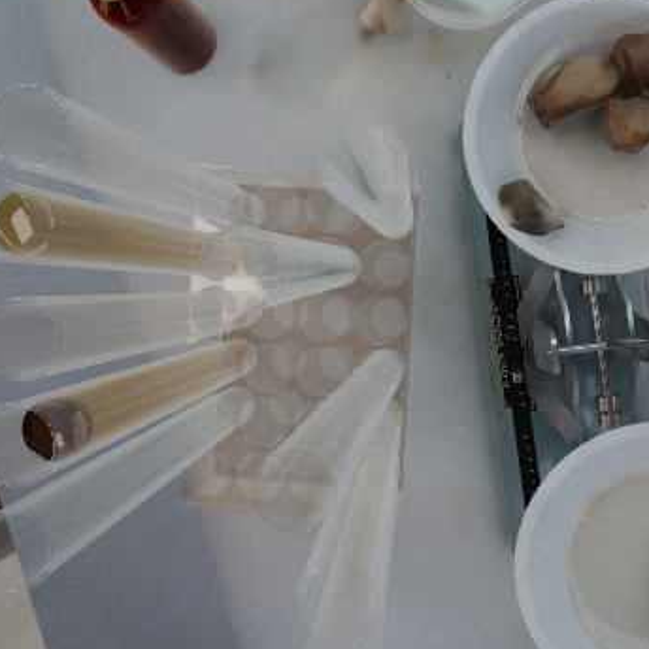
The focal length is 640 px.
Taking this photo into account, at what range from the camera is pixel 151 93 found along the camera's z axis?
0.303 m

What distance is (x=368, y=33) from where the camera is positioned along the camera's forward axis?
11.04 inches

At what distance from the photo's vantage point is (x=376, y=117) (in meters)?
0.281

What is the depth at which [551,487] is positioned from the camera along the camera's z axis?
0.172 meters

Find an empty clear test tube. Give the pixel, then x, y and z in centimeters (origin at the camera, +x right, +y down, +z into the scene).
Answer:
(374, 161), at (1.5, -4.2, 16.1)

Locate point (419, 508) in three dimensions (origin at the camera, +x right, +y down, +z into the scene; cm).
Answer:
(4.6, 8.2, 28.6)

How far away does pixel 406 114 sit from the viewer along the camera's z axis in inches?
10.96

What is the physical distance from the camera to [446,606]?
0.285 m

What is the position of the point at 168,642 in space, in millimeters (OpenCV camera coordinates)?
(-68, 149, 319)

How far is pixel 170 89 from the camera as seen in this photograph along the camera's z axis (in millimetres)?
301

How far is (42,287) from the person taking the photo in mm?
325

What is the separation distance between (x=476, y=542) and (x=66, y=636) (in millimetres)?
206
